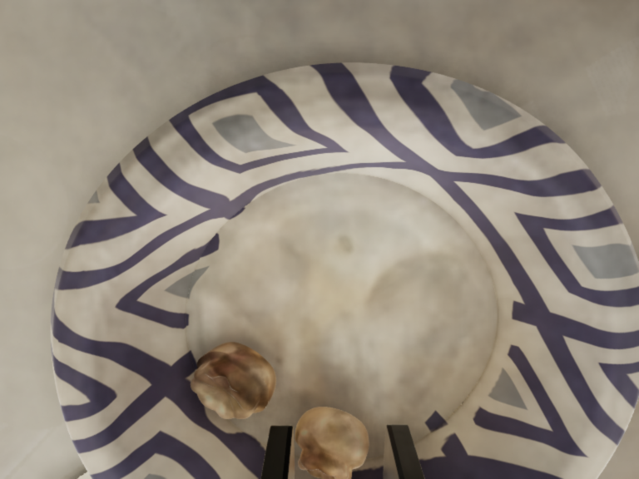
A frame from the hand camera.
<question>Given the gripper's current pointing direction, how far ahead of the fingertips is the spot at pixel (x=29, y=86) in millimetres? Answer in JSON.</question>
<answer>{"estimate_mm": 22}</answer>
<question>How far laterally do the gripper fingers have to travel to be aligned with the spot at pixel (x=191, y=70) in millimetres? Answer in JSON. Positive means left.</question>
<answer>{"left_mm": 43}</answer>
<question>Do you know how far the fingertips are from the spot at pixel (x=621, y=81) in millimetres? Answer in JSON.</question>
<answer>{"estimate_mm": 139}</answer>
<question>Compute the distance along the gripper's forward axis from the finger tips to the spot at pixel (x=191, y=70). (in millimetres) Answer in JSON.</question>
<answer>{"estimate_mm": 21}</answer>
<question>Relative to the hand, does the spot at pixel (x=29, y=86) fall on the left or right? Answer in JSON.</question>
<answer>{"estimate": "left"}</answer>
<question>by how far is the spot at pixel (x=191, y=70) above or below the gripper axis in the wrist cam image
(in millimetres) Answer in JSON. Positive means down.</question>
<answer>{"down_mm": -115}</answer>
